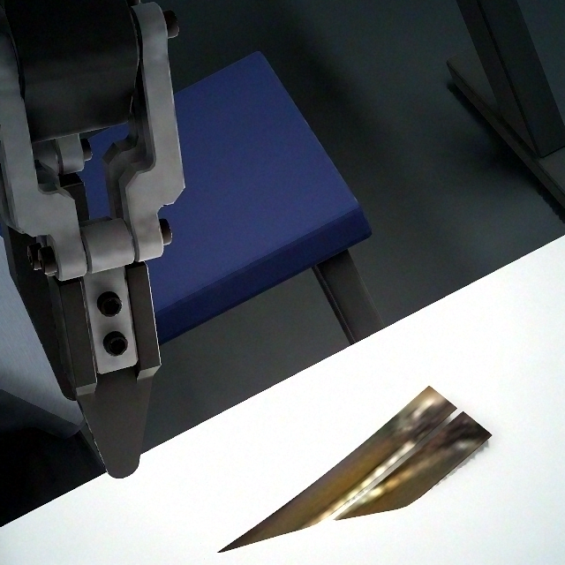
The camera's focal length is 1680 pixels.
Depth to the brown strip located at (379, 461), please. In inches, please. Around 19.0 inches.
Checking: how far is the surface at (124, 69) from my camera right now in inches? Close to 13.3 inches.
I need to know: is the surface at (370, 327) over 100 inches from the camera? No.
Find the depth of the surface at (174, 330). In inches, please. 45.5 inches or so.
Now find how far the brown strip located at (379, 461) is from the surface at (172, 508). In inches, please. Estimated: 2.7 inches.
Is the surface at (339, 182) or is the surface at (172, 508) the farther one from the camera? The farther one is the surface at (339, 182).
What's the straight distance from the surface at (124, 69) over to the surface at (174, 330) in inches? Just about 32.4 inches.
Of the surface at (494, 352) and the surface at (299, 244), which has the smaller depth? Going with the surface at (494, 352).
